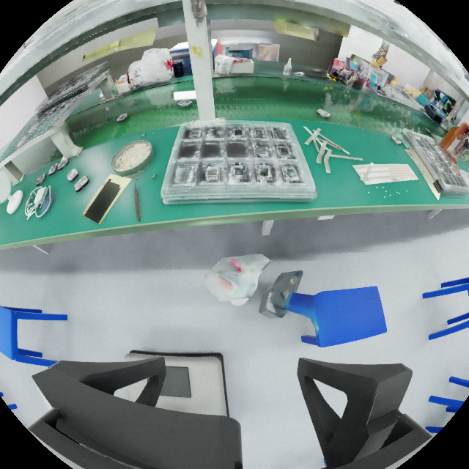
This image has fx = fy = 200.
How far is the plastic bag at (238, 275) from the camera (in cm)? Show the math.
Physical size ≈ 18.8 cm
Edge pixels: (217, 298), (258, 254)
Size in pixels = √((258 − 217)² + (298 − 254)²) = 60 px
Depth = focal length × physical size ÷ size in pixels = 200 × 18.8 ÷ 60 = 62.7 cm
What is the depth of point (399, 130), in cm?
56.2
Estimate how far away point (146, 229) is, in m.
0.367
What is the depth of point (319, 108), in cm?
56.3
